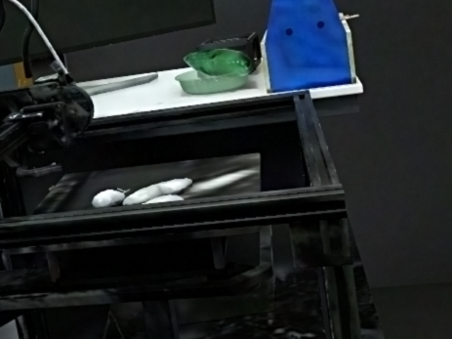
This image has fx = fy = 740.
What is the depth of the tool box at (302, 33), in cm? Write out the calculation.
Actual span ~ 11.5 cm
Edges: (262, 38), (349, 28)
Span in the image = sqrt((349 - 262)**2 + (38 - 28)**2) = 88 px
Distance from the camera = focal length * actual span / span in the image = 740 * 11.5 / 88 = 96.7 cm
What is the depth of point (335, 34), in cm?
92.4
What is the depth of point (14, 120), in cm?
84.4
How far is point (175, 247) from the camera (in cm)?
73.2
